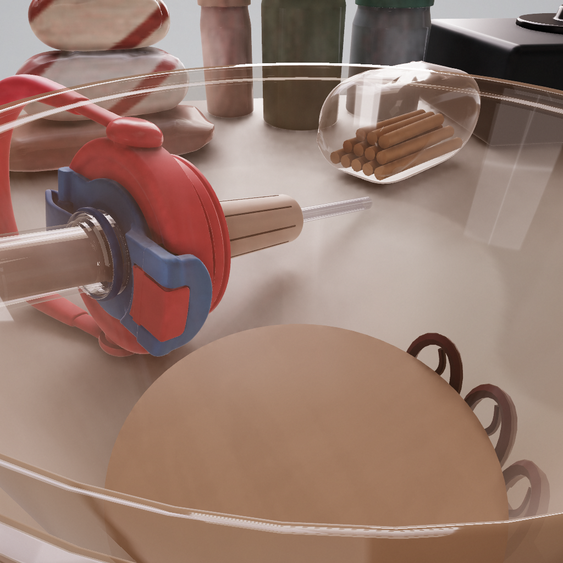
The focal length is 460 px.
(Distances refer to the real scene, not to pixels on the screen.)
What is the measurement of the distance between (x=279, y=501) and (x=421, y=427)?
3.1 centimetres

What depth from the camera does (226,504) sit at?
0.250 feet

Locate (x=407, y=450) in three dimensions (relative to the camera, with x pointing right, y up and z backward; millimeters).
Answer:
(23, -31, -85)

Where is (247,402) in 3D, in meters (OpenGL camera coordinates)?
(-0.007, -0.024, -0.094)

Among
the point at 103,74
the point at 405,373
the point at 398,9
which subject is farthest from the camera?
the point at 398,9

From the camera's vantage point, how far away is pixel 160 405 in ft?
0.305

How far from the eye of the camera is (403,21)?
44.3 centimetres

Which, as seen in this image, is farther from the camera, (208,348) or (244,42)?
(244,42)

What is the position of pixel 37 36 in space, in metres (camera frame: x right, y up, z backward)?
(-0.190, 0.191, -0.359)

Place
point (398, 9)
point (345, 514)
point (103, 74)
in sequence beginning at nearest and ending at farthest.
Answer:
point (345, 514) < point (103, 74) < point (398, 9)

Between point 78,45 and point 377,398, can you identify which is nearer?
point 377,398

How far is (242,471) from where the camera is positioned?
81 millimetres

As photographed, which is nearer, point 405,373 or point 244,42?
point 405,373

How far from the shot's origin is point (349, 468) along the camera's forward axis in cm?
8.2

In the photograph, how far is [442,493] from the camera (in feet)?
0.255

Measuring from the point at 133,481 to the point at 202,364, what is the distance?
29 mm

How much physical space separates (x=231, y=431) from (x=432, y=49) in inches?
21.66

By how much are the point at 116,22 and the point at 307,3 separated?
6.36 inches

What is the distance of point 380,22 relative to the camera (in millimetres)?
447

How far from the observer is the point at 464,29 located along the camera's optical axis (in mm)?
460

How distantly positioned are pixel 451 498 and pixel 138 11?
403 mm

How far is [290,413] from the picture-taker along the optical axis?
91 millimetres
